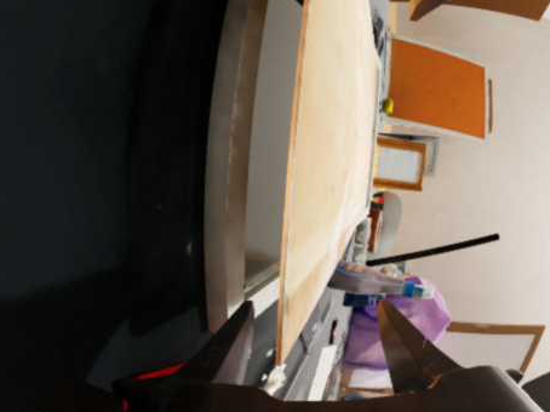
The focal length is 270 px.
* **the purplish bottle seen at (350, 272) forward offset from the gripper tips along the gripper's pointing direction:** 26.9 centimeters
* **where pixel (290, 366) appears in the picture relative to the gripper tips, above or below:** Below
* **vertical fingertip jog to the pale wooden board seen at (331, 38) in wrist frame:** Up: 13.4 centimeters
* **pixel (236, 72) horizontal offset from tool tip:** Left: 4.8 centimeters
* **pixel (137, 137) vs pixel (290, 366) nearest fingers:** Pixel (137, 137)
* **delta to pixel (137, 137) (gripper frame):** Left: 8.3 centimeters / up: 8.7 centimeters / forward: 1.3 centimeters
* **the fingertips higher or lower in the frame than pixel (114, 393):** Higher
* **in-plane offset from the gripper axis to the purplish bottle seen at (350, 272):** Right: 7.2 centimeters / down: 19.6 centimeters
